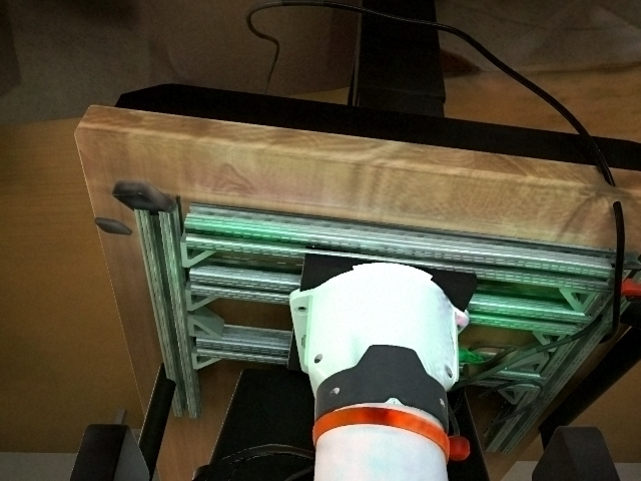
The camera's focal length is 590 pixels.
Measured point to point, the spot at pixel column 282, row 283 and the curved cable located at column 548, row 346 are 28.4 cm apart.
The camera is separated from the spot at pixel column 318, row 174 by 54.4 cm.
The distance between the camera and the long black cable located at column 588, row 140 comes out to 56.6 cm.
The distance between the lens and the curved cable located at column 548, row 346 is 61.7 cm.
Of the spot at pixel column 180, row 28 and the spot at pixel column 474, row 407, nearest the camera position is the spot at pixel column 474, row 407.
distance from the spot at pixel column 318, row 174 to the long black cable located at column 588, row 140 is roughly 26.1 cm
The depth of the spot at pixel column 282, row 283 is 61.7 cm.
